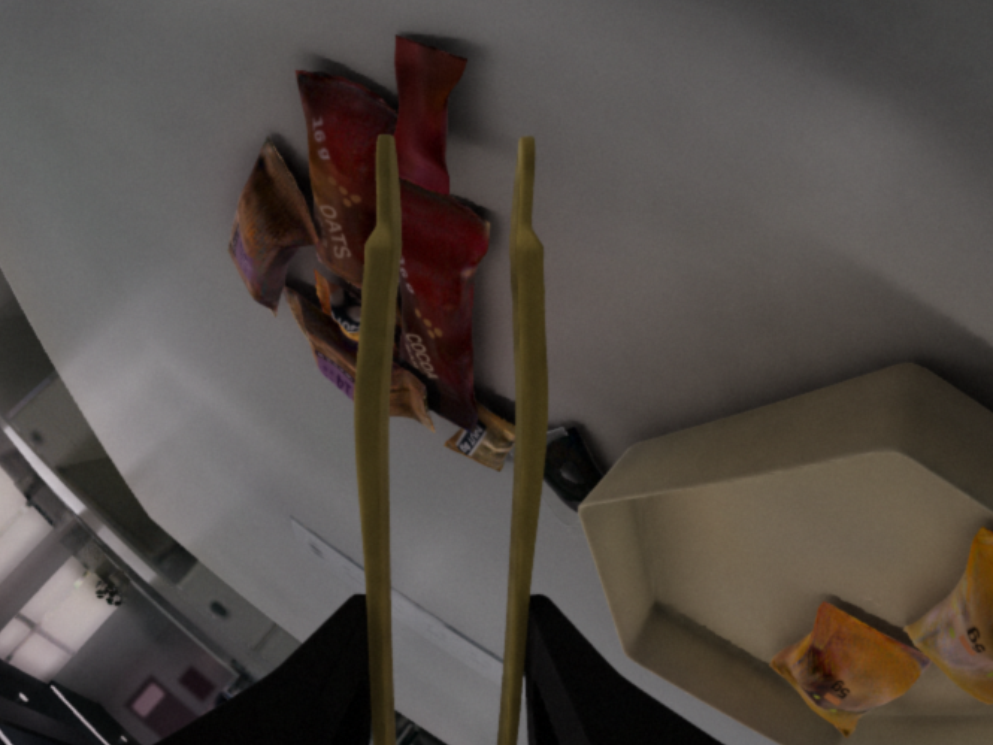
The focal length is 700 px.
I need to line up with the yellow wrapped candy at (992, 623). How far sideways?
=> right by 15.9 centimeters
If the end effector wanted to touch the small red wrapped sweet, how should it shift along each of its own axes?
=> left by 0.9 centimeters, then up by 8.8 centimeters, then forward by 10.4 centimeters
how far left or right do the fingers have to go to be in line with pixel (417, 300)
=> left by 1.3 centimeters
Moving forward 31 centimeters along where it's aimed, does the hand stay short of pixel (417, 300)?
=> no
